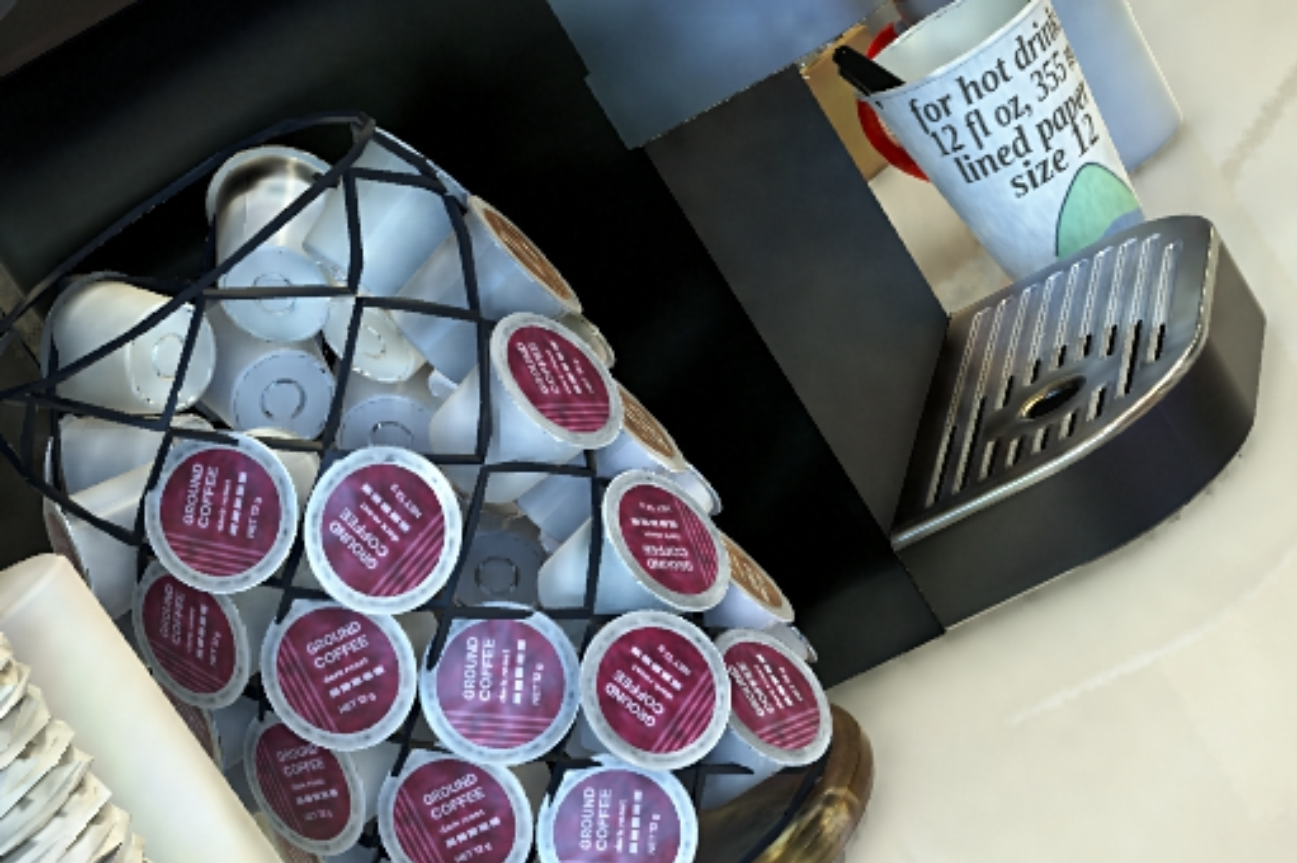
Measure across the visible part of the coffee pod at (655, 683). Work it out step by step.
True span: about 5.0 cm
Edges: (639, 768), (669, 614)
Span in the image = sqrt((669 - 639)^2 + (768 - 614)^2) = 157 px
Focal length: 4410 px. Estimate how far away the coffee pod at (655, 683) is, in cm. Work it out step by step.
Depth = focal length * true span / span in the image = 4410 * 5.0 / 157 = 140.4 cm
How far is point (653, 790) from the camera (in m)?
1.377
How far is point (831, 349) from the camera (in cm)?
155.3
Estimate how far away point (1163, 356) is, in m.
1.523
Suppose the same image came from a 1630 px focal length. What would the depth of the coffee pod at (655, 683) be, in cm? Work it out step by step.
Depth = focal length * true span / span in the image = 1630 * 5.0 / 157 = 51.9 cm
